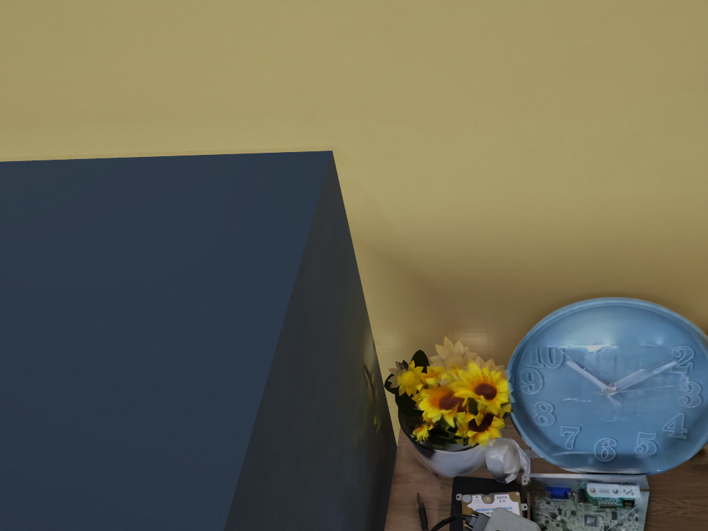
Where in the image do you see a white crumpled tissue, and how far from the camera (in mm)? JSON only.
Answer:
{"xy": [501, 469], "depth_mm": 1060}

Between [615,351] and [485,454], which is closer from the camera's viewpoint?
[615,351]

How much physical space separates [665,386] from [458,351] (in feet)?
0.81

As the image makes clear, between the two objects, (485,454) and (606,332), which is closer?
(606,332)

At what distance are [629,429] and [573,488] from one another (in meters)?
0.10

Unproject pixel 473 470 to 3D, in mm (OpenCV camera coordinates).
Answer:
(152, 262, 1122)

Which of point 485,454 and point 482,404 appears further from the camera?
point 485,454

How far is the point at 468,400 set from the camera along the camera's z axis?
103.4cm

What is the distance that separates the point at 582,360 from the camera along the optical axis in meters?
1.05

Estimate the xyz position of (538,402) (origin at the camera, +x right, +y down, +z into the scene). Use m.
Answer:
(0.227, 0.168, 1.077)

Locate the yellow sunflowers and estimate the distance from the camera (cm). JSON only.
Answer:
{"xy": [467, 404], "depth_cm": 103.2}

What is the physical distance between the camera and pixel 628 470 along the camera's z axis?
106.7 cm

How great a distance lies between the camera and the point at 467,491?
1.08m

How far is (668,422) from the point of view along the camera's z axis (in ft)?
3.46

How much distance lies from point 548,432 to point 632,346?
15.1 centimetres

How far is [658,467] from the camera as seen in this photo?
1054mm

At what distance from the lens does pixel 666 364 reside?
1028 millimetres

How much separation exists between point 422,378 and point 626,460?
0.28m

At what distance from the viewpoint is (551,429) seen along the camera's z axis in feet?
3.56
